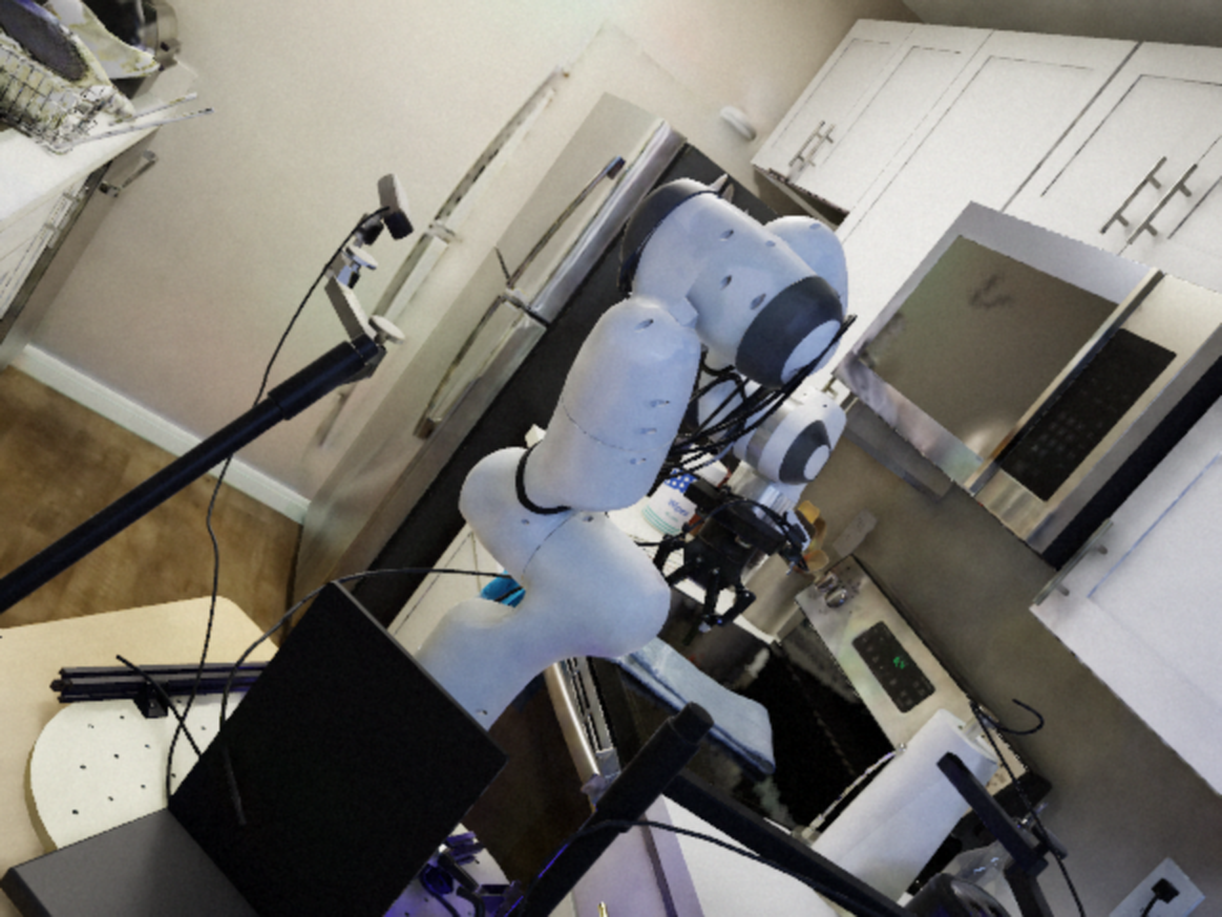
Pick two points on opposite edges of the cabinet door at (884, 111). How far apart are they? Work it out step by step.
Real size: about 52.1 cm
Opposite edges: (818, 196), (952, 26)
Size in the image = sqrt((952 - 818)^2 + (196 - 26)^2) = 216 px
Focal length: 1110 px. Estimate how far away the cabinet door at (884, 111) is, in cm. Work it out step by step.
Depth = focal length * real size / size in the image = 1110 * 52.1 / 216 = 267.7 cm
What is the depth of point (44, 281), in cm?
265.3
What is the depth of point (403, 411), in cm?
312.6
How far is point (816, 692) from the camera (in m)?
2.27
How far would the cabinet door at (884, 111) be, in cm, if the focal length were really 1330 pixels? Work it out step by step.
Depth = focal length * real size / size in the image = 1330 * 52.1 / 216 = 320.8 cm
